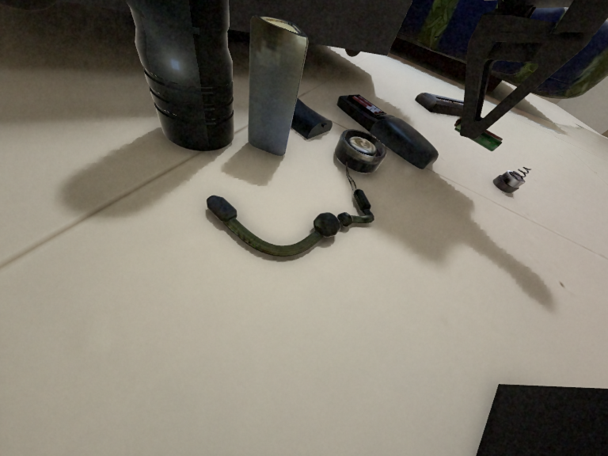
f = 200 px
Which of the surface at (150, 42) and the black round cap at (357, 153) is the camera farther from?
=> the black round cap at (357, 153)
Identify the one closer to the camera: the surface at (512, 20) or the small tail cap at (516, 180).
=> the surface at (512, 20)
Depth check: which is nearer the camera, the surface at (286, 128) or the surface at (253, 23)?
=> the surface at (253, 23)
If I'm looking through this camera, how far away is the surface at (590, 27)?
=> approx. 118 mm
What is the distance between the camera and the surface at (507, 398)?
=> approx. 98 mm
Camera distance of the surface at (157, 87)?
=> approx. 121 mm
